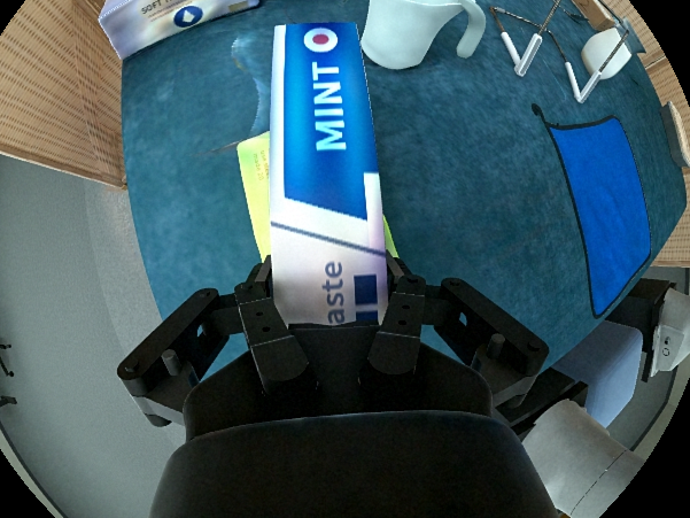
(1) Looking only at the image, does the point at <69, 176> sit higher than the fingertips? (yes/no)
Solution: Yes.
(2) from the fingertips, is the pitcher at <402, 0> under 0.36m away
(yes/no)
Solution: Yes.
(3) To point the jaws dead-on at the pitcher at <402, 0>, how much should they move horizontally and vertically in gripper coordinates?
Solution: 0.062m right, 0.202m up.
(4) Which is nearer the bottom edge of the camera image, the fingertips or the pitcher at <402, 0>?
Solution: The fingertips.
